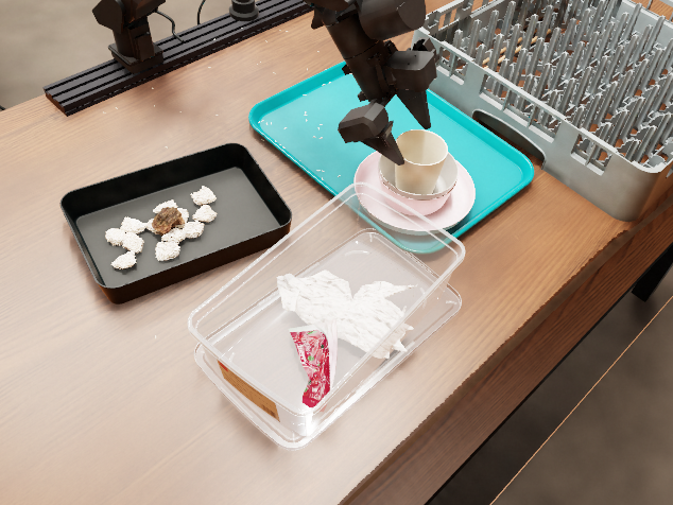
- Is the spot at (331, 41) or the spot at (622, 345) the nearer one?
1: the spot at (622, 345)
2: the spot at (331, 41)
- 2
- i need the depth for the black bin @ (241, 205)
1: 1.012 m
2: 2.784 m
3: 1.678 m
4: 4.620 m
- 1
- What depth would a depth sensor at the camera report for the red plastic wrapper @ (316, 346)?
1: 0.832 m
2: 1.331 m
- 1
